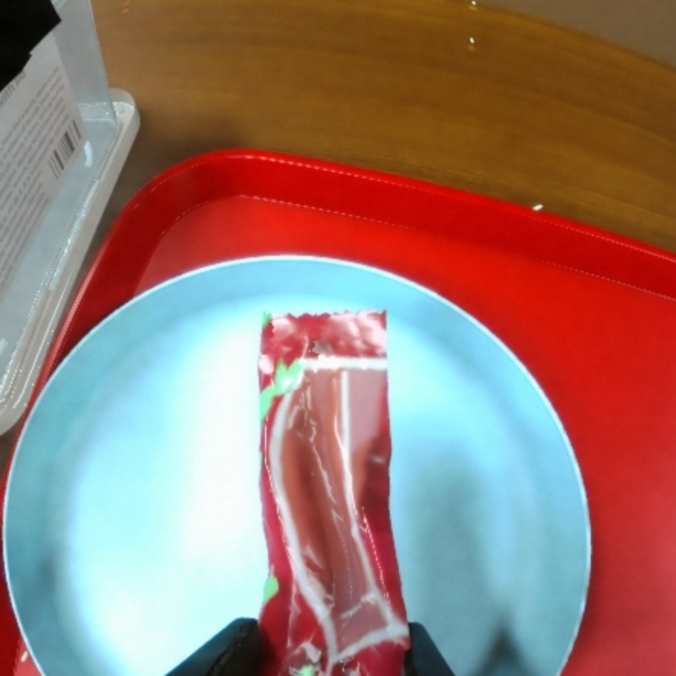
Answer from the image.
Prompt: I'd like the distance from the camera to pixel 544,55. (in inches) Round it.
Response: 10 in

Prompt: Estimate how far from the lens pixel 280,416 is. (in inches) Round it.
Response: 4 in

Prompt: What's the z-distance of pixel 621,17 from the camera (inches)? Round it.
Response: 10 in

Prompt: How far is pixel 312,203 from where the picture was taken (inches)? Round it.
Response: 8 in

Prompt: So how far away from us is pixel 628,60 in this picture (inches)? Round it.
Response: 10 in

